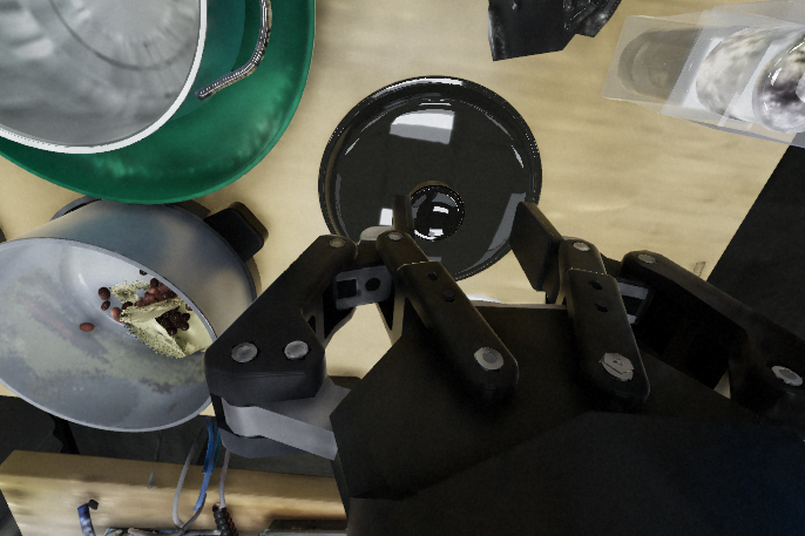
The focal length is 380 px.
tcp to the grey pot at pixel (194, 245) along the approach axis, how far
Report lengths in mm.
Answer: 11
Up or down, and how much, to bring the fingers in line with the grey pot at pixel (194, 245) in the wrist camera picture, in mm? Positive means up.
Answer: -23
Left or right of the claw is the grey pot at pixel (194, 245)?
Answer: left
